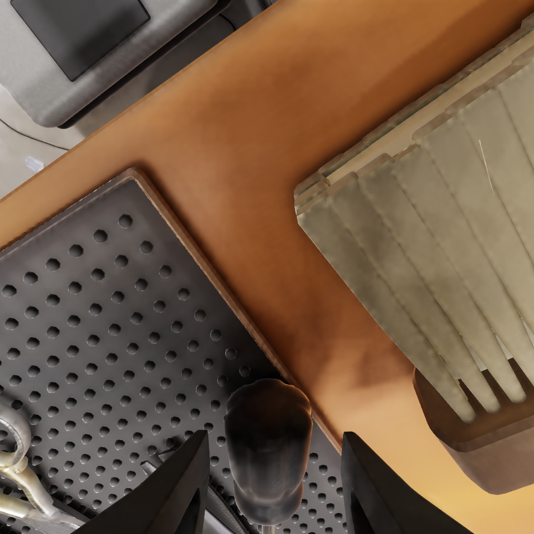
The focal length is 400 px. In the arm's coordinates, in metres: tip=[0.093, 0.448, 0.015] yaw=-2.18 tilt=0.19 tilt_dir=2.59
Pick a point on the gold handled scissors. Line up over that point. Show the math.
Gold handled scissors: at (59, 527)
Going straight down, the gripper lands at: (275, 400)
Error right in the picture ≈ -0.083 m
Error up in the picture ≈ -0.061 m
Picture right, in the arm's axes = (cos(yaw), sin(yaw)) = (cos(-2.18), sin(-2.18)) = (-0.572, -0.820)
Picture up, in the arm's axes = (-sin(yaw), cos(yaw)) = (0.820, -0.572)
Move = error right × picture right + error up × picture up = -0.083 × (-0.572, -0.820) + (-0.061) × (0.820, -0.572) = (-0.003, 0.103) m
Target = tip + move = (0.093, 0.448) + (-0.003, 0.103) = (0.090, 0.551) m
Length of the move = √((-0.003)² + 0.103²) = 0.103 m
Lined up to begin with (within 0.02 m)? 0.103 ≥ 0.02, so no
